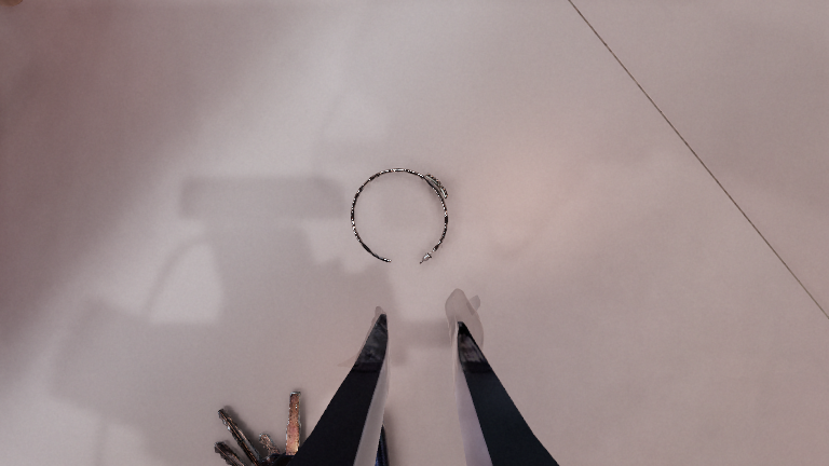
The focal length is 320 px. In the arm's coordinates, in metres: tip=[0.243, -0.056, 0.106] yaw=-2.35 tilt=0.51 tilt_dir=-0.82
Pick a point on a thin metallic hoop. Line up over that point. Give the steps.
Thin metallic hoop: at (366, 182)
Where the gripper would land: (414, 269)
Offset right in the picture ≈ -0.027 m
Offset up in the picture ≈ 0.050 m
Picture right, in the arm's axes = (cos(yaw), sin(yaw)) = (cos(-2.35), sin(-2.35)) = (-0.703, -0.711)
Picture up, in the arm's axes = (-sin(yaw), cos(yaw)) = (0.711, -0.703)
Move = offset right · picture right + offset up · picture up = -0.027 · (-0.703, -0.711) + 0.050 · (0.711, -0.703) = (0.055, -0.016) m
Goal = tip + move = (0.243, -0.056) + (0.055, -0.016) = (0.298, -0.072) m
Distance to move = √(0.055² + (-0.016)²) = 0.057 m
Already lined up (within 0.02 m)? 0.057 ≥ 0.02, so no
